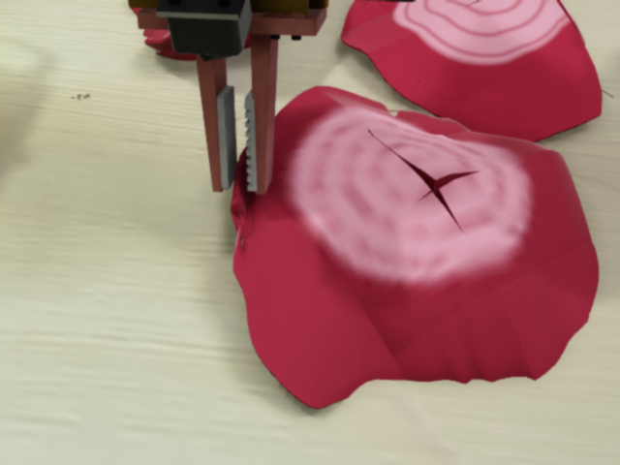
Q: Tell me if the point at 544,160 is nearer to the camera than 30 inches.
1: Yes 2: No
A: 1
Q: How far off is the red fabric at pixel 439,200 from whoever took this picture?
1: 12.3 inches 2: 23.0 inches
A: 1
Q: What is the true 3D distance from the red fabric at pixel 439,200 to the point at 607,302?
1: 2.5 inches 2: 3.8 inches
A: 2
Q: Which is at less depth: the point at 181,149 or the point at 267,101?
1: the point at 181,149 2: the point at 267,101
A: 2
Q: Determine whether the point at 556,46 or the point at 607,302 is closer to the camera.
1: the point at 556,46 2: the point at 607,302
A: 2
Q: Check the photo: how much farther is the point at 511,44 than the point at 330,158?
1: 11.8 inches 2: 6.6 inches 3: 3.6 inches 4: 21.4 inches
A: 3
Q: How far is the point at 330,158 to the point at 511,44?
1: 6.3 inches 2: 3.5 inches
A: 1
